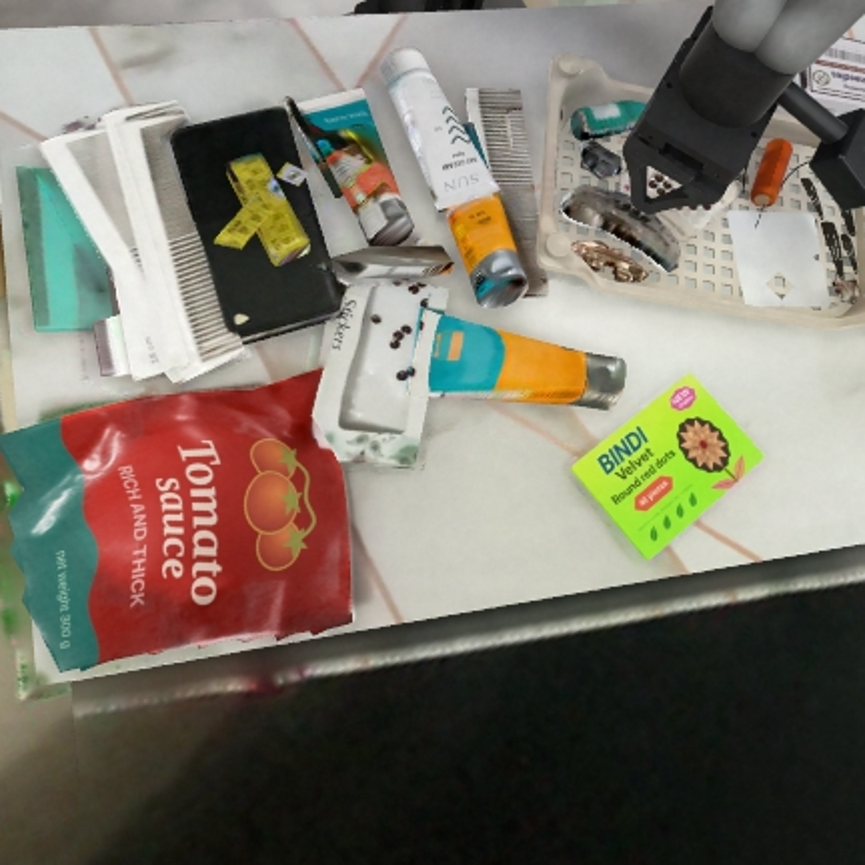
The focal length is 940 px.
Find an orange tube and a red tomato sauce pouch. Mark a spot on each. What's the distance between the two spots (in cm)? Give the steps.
Orange tube: at (499, 255), depth: about 63.2 cm
Red tomato sauce pouch: at (181, 487), depth: about 57.1 cm
Gap in the image plane: about 25.2 cm
Depth gap = 63.2 - 57.1 = 6.1 cm
Total distance = sqrt(gap in the image plane^2 + depth gap^2) = sqrt(25.2^2 + 6.1^2) = 25.9 cm
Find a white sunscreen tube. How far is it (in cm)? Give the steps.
Pixel: (431, 109)
Edge pixels: (394, 50), (468, 198)
Size in the image = sqrt((468 - 394)^2 + (198 - 50)^2) = 165 px
True size: about 12.4 cm
Depth = focal length * true size / size in the image = 940 * 12.4 / 165 = 70.6 cm
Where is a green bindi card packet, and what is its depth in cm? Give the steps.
Pixel: (661, 469)
Edge pixels: (630, 420), (706, 509)
Size in the image = sqrt((706 - 630)^2 + (509 - 420)^2) = 117 px
True size: about 7.9 cm
Depth = focal length * true size / size in the image = 940 * 7.9 / 117 = 63.5 cm
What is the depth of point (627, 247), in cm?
69.2
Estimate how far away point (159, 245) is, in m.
0.629
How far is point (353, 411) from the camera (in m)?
0.616
